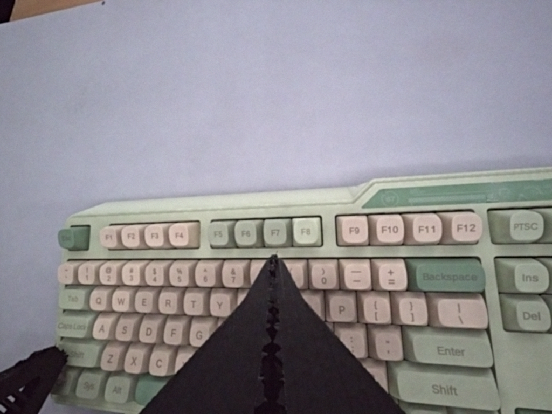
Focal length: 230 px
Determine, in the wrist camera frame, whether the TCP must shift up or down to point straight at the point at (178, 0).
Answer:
up
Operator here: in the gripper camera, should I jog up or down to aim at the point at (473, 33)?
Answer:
up
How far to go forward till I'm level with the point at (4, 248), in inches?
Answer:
4.3 in
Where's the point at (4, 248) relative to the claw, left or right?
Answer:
left
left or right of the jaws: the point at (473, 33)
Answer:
right
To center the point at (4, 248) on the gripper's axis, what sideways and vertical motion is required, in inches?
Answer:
left 11.0 in, down 3.1 in
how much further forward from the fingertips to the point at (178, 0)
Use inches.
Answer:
10.2 in
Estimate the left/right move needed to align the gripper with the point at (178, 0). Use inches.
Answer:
left 4.2 in
